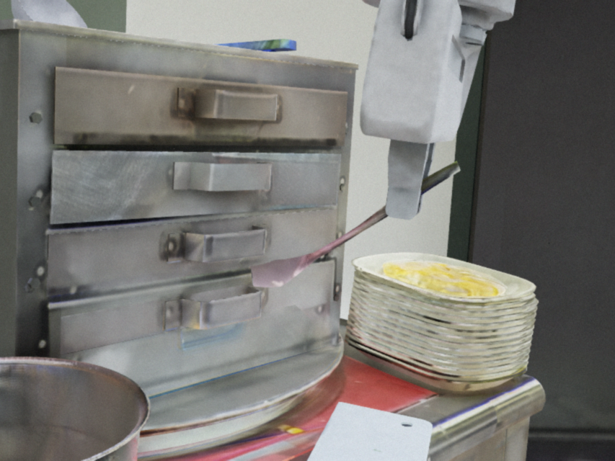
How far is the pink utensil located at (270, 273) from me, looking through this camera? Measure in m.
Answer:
Somewhere near 0.50m.
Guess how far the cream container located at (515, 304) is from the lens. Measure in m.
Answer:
It's 0.78m away.
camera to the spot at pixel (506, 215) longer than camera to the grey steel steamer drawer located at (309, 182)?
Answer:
Yes
